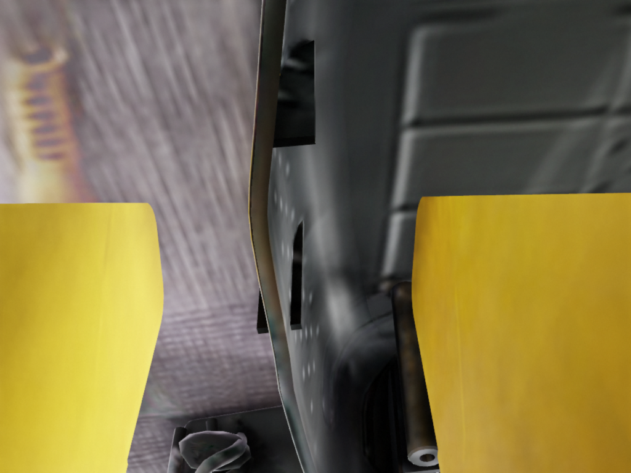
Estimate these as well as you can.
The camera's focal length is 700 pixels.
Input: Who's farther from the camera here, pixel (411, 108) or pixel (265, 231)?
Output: pixel (411, 108)
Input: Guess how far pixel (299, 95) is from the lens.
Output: approximately 7.7 cm
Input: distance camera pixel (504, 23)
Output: approximately 8.7 cm
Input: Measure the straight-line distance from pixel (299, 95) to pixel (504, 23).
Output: approximately 2.9 cm
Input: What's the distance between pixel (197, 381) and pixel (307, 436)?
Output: approximately 5.1 cm
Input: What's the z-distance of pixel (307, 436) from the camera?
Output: approximately 9.8 cm
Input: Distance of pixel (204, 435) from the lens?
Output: approximately 13.9 cm
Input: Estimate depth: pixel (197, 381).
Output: approximately 14.4 cm
